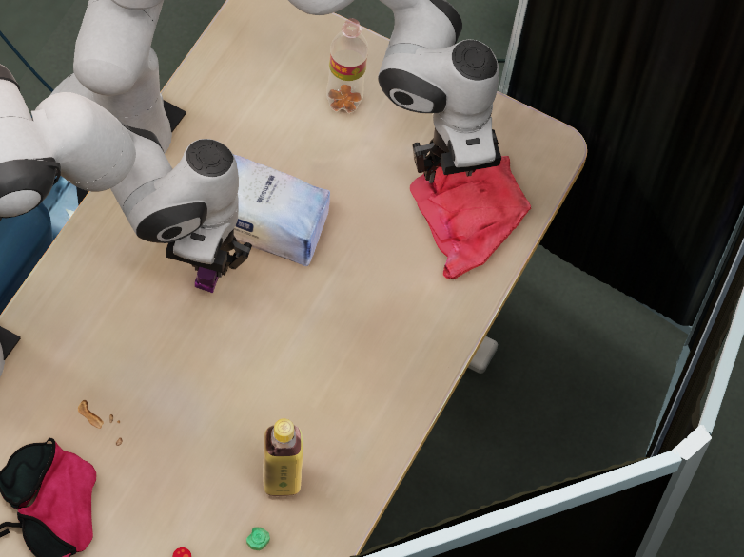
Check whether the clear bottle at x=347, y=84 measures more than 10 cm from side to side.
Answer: no
